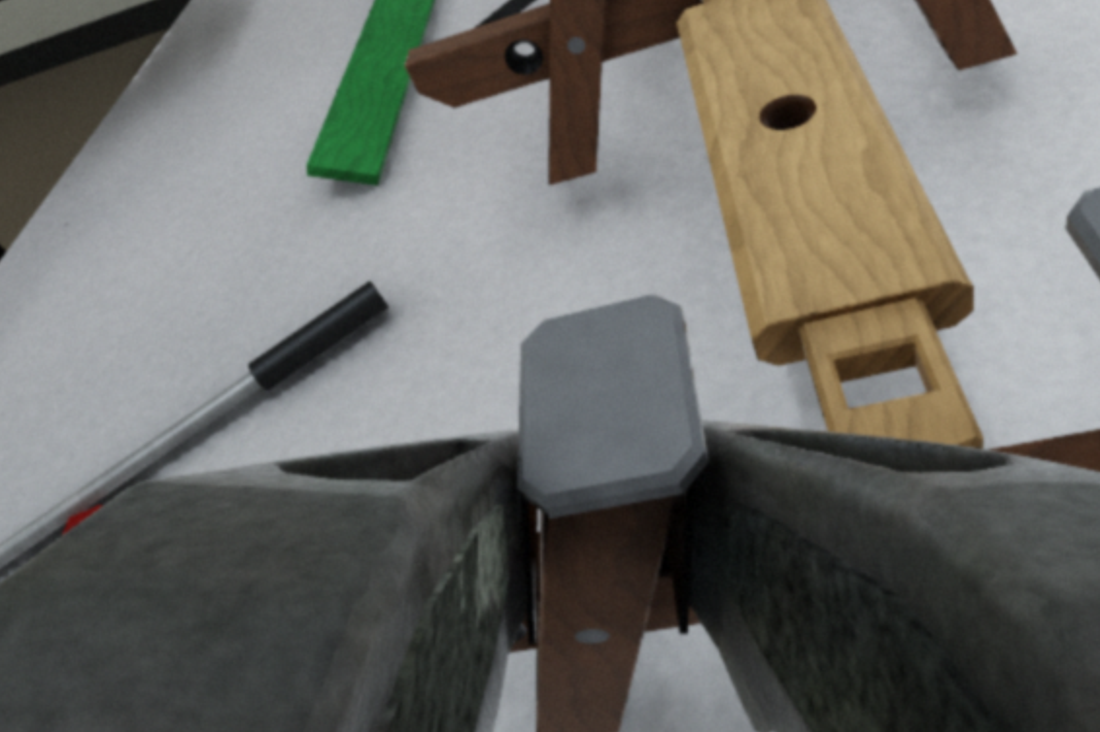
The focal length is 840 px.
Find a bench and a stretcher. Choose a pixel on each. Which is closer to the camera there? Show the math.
Bench: pixel (389, 20), depth ~ 40.7 cm
Stretcher: pixel (762, 90), depth ~ 18.4 cm
Depths: 18.4 < 40.7
Answer: stretcher
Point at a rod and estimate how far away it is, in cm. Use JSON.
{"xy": [315, 332], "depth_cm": 26.5}
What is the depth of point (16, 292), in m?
0.370
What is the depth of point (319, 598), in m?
0.042
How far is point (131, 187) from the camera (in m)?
0.405
